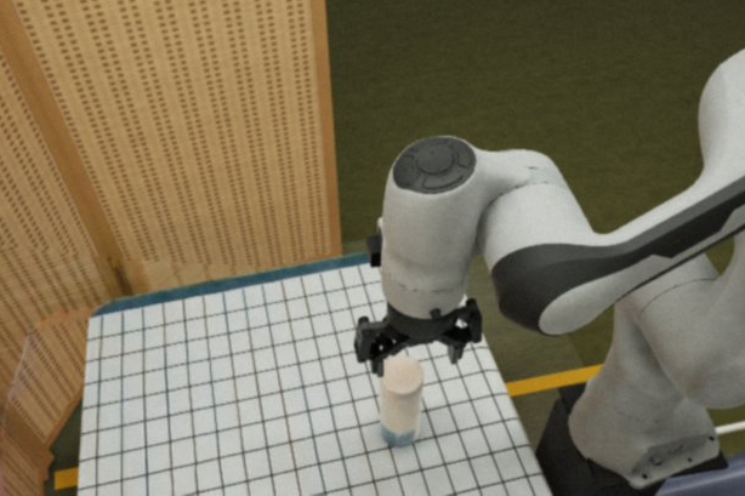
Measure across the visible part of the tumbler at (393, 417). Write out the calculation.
Physical size ~ 6.0 cm
Opposite edges: (379, 417), (419, 419)
Size in the image = sqrt((419 - 379)**2 + (419 - 417)**2) = 40 px
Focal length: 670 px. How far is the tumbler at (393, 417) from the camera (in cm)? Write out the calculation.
Distance from the camera = focal length * physical size / size in the image = 670 * 6.0 / 40 = 100.5 cm
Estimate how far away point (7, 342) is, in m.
1.585
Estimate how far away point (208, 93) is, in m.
1.644
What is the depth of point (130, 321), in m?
1.264
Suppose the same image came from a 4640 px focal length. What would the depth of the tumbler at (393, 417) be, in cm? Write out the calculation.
Distance from the camera = focal length * physical size / size in the image = 4640 * 6.0 / 40 = 696.0 cm
